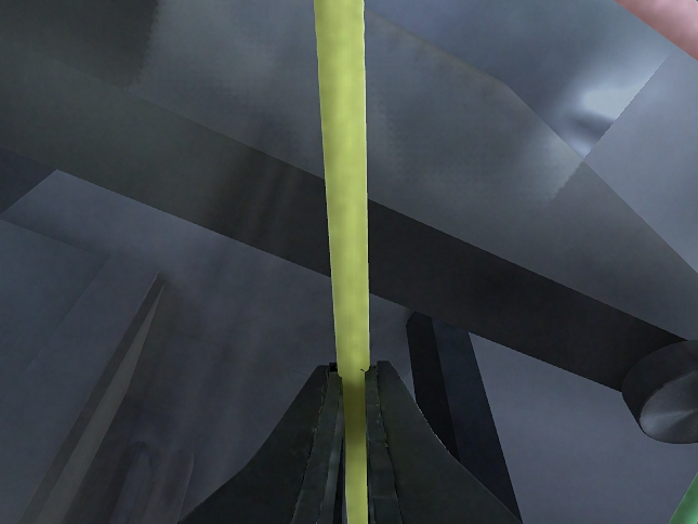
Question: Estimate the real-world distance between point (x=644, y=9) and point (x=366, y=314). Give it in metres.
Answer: approx. 0.064 meters

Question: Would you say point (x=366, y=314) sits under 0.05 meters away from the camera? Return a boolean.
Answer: false

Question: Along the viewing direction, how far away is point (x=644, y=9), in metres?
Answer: approx. 0.076 meters

